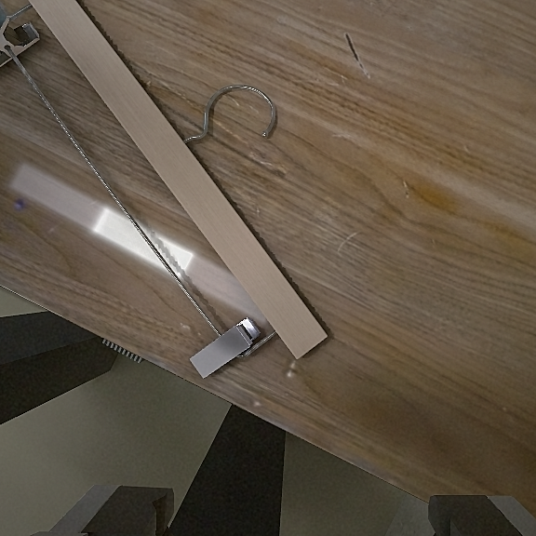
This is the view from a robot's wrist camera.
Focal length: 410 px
[request] Would the wooden clip hanger near [175, 155] remain out ahead of the end effector after it moves 10 inches forward?
[reply] No
[request] Would the spot at [381, 373] remain out ahead of the end effector after it moves 6 inches forward?
[reply] Yes
[request] Would the spot at [439, 144] remain out ahead of the end effector after it moves 4 inches forward?
[reply] Yes
[request] Would the spot at [113, 170] remain out ahead of the end effector after it moves 16 inches forward?
[reply] No
[request] how far is the wooden clip hanger near [175, 155] off the gripper line vertically in the hand cam
(in inches)
[reply] Up 5.4 inches
[request] Gripper needs to go left or right to reach the wooden clip hanger near [175, 155]?
[reply] Left
[request] Would a move to the left bring the gripper in line with the spot at [439, 144]?
[reply] No
[request] With a tolerance of 2 inches, is the gripper pointed at the spot at [381, 373]?
[reply] No
